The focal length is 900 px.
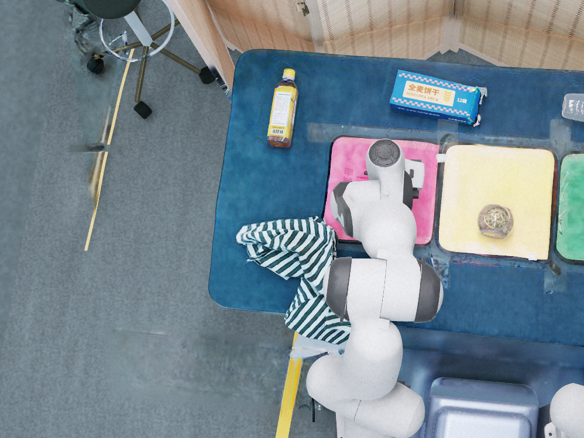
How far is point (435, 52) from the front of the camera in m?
3.15

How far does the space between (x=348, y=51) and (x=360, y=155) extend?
1.648 feet

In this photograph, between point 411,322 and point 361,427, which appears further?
point 411,322

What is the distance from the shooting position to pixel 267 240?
2312mm

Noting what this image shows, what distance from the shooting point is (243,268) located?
92.22 inches

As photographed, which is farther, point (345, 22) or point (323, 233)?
point (345, 22)

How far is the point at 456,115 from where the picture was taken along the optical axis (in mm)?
2318

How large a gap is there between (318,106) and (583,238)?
769mm

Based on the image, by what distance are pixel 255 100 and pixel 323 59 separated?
0.713ft

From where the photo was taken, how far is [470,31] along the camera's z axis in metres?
3.00

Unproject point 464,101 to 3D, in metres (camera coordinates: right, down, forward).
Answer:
(0.449, -0.305, 2.324)

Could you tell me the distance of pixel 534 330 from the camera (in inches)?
86.56

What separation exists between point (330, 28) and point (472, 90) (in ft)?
1.52

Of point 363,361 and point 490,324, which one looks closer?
point 363,361

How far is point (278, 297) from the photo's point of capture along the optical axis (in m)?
2.31

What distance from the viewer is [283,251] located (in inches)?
91.26

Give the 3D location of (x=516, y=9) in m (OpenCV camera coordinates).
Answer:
(0.678, -0.635, 2.706)
